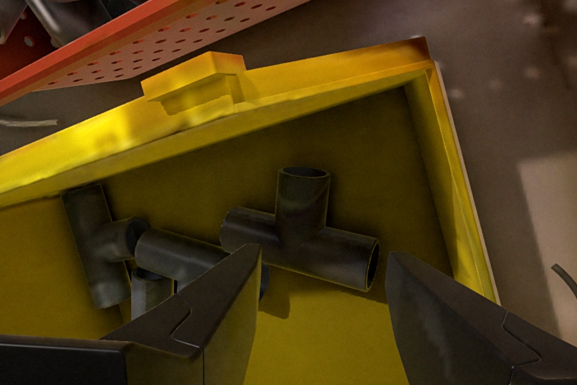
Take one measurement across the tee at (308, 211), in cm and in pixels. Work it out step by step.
True span ≈ 4.4 cm
Opposite edges: (292, 271), (321, 169)
Span in the image = √((321 − 292)² + (271 − 169)²) = 106 px
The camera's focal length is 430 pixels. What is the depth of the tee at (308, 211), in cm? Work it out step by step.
Distance = focal length × true span ÷ span in the image = 430 × 4.4 ÷ 106 = 17.8 cm
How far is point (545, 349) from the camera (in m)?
0.062
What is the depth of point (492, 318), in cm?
7.1
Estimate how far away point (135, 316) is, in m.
0.221
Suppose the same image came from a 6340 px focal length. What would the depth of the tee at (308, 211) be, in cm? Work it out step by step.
Distance = focal length × true span ÷ span in the image = 6340 × 4.4 ÷ 106 = 263.2 cm
